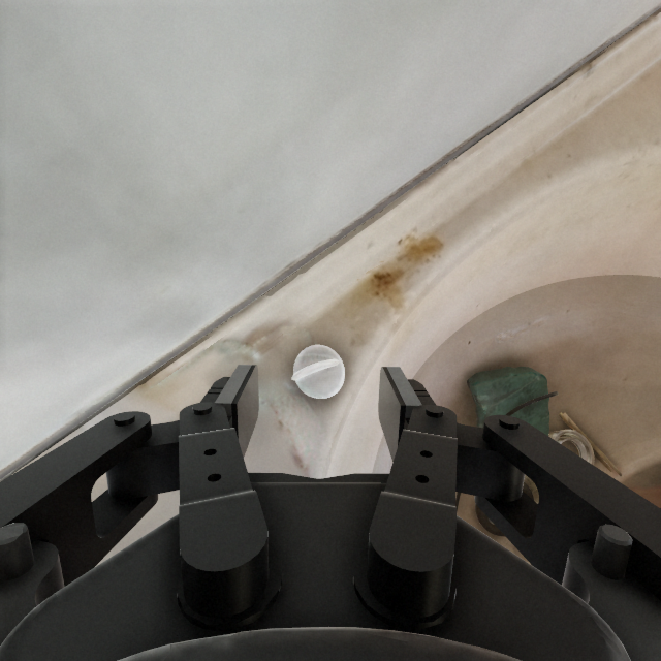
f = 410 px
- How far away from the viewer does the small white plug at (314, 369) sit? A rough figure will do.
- 18 cm
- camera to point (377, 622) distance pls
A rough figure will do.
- 5 cm
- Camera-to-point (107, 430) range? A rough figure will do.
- 10 cm
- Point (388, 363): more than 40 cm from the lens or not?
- no
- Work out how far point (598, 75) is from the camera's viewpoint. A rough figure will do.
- 22 cm
